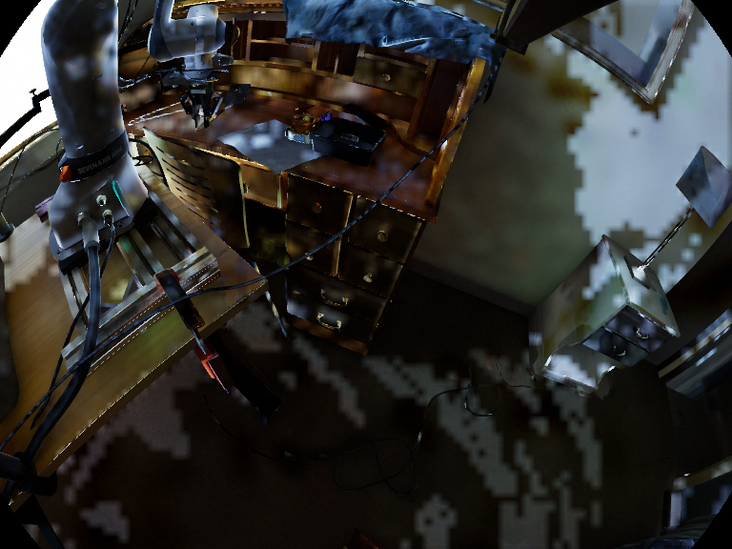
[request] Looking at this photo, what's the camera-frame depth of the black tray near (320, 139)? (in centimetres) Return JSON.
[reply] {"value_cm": 65.9}
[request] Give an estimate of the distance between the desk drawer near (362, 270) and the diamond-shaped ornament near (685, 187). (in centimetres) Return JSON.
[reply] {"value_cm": 124.9}
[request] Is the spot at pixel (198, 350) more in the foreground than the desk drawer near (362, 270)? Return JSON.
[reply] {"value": true}
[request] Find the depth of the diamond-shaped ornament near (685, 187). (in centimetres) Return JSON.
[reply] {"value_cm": 57.4}
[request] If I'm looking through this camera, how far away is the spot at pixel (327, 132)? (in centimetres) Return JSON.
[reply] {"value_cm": 75.0}
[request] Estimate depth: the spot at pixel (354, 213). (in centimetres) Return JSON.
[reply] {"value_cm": 70.3}
